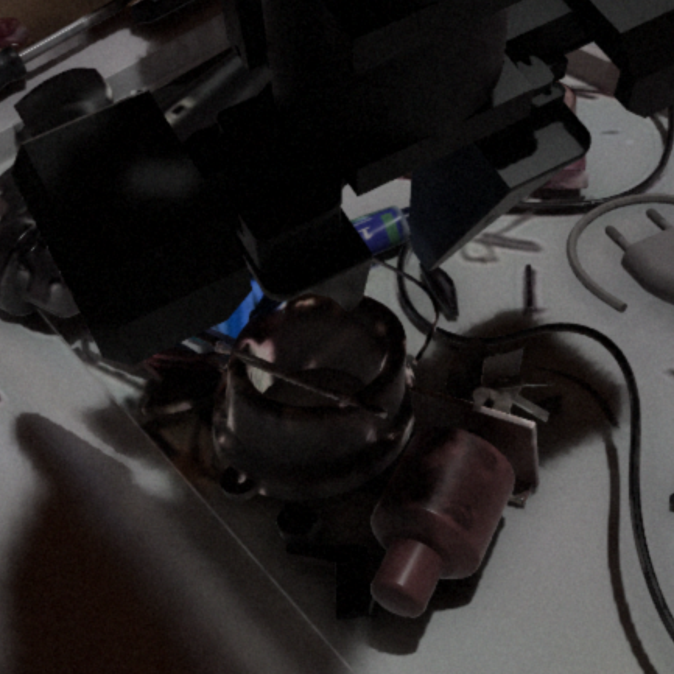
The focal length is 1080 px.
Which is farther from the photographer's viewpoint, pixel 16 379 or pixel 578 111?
pixel 578 111

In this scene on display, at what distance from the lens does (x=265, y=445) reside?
1.188 ft

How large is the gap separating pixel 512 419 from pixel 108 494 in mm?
123

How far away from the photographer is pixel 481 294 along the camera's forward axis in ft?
1.37

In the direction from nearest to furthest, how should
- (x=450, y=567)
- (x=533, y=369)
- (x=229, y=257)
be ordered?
(x=229, y=257)
(x=450, y=567)
(x=533, y=369)

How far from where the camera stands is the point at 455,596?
1.074 feet

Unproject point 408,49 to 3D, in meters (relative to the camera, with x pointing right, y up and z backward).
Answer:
(0.015, 0.059, -0.221)

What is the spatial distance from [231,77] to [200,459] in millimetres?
206

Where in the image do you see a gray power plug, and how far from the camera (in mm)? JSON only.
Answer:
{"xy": [671, 277], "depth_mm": 388}

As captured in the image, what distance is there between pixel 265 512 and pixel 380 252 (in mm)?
133

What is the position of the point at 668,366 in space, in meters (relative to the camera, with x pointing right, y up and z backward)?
(0.115, -0.010, -0.377)

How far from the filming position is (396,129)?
0.25 meters

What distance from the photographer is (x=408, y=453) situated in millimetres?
330

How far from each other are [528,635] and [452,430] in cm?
6.4

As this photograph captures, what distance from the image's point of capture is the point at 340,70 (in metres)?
0.23

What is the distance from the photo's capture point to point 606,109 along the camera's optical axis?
490 mm

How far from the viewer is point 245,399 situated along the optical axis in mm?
363

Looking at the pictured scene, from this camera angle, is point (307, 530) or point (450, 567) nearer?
point (450, 567)
